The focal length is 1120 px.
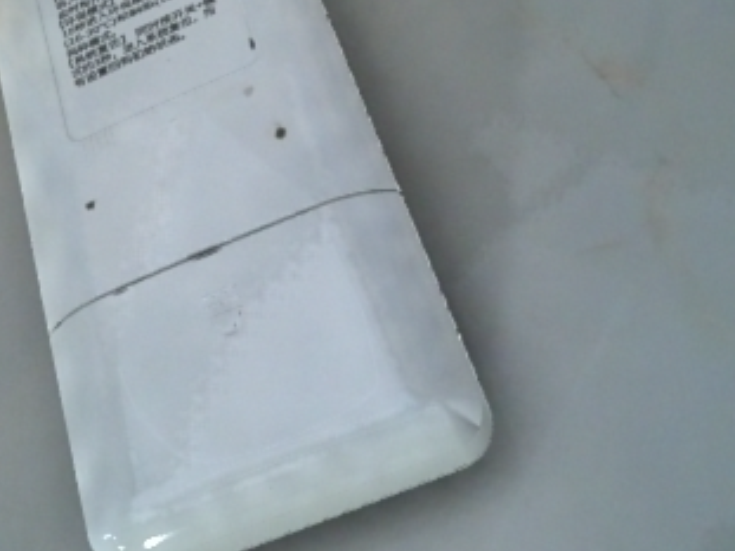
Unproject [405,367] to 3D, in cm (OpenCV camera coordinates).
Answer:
(0.4, 1.1, 14.0)

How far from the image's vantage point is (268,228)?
151 mm

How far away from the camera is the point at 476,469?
0.500 feet

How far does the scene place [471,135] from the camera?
172mm

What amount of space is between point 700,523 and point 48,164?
10.2cm

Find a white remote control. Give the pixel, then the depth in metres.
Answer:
(135, 102), 0.165 metres

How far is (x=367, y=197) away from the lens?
151mm

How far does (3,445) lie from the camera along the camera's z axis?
173 millimetres

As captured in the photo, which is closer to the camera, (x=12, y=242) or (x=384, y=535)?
(x=384, y=535)

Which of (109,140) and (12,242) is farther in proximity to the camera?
(12,242)

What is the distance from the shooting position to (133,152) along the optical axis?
0.528ft

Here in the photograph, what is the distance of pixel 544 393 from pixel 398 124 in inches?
1.94

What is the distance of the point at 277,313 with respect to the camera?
5.73 inches

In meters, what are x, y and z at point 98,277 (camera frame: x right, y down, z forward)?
(-0.038, 0.000, 0.154)

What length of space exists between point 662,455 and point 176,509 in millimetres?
61

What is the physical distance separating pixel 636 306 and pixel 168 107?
7.1cm

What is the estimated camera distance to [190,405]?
0.14m
